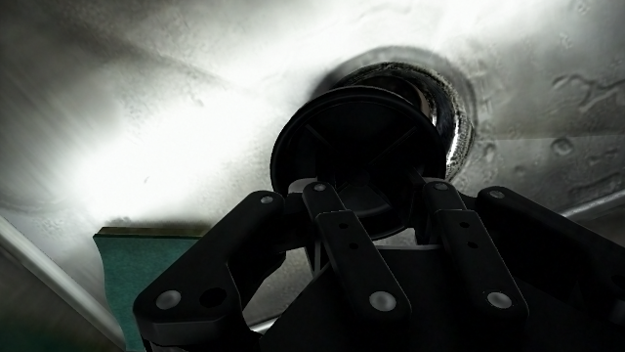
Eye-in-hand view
Input: Is the point at (x=505, y=118) nearer to the camera than the point at (x=583, y=311), or the other way round? Answer in a sentence.
Output: Between the point at (x=583, y=311) and the point at (x=505, y=118), the one that comes first in depth is the point at (x=583, y=311).
Input: Please report the distance between the lens and the point at (x=150, y=249). Answer in a sentence.
Output: The z-distance from the camera to the point at (x=150, y=249) is 21.6 cm.
Input: In three-dimensional space, how far apart are the point at (x=288, y=86) and the point at (x=150, y=249)? Answer in a sentence.
Output: Going straight from the point at (x=288, y=86) to the point at (x=150, y=249) covers 13.8 cm.
Input: Estimate the distance that separates the point at (x=468, y=25) and the point at (x=505, y=118). Answer in a sentence.
Output: The estimated distance from the point at (x=505, y=118) to the point at (x=468, y=25) is 6.4 cm.
